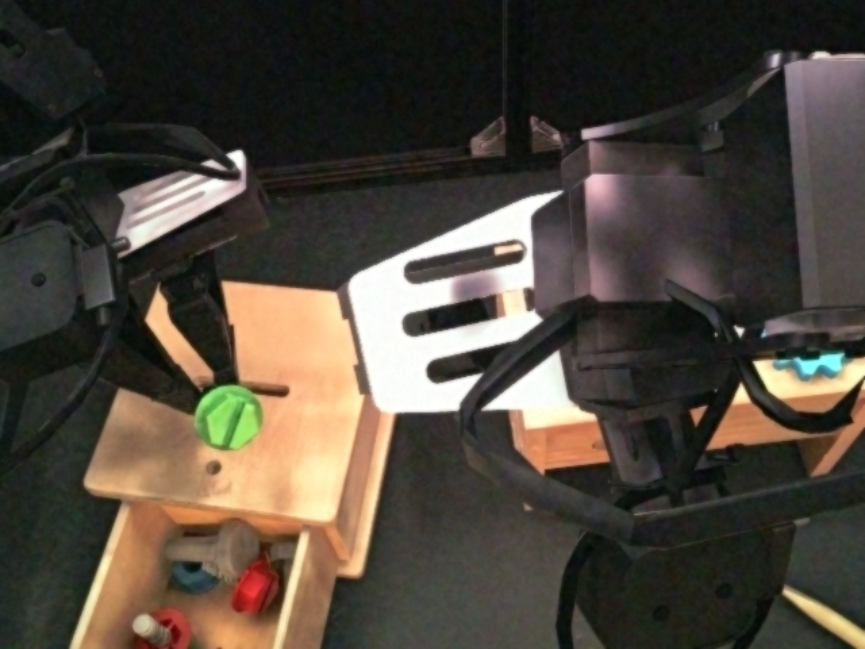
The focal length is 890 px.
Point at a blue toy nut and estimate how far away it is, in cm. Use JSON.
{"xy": [202, 582], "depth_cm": 56.0}
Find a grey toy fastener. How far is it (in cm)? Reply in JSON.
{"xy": [241, 536], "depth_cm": 53.8}
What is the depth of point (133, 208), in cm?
41.0
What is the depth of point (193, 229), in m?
0.406
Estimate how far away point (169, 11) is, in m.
0.616
